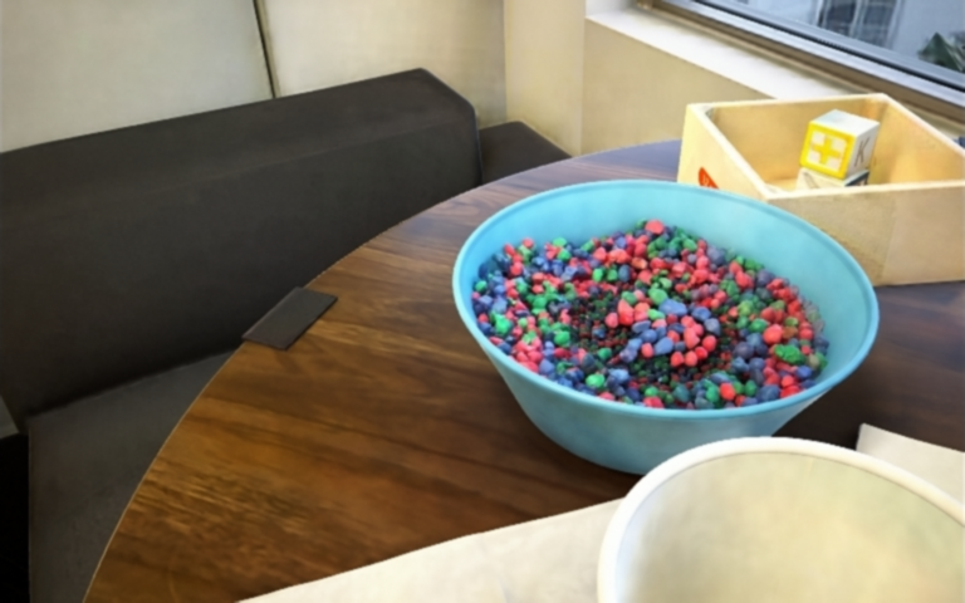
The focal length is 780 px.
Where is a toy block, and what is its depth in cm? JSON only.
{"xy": [851, 137], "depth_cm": 44.9}
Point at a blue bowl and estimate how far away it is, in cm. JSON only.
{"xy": [567, 420], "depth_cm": 29.9}
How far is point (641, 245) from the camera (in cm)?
39.2
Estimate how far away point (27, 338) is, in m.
1.293
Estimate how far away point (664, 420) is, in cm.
26.9
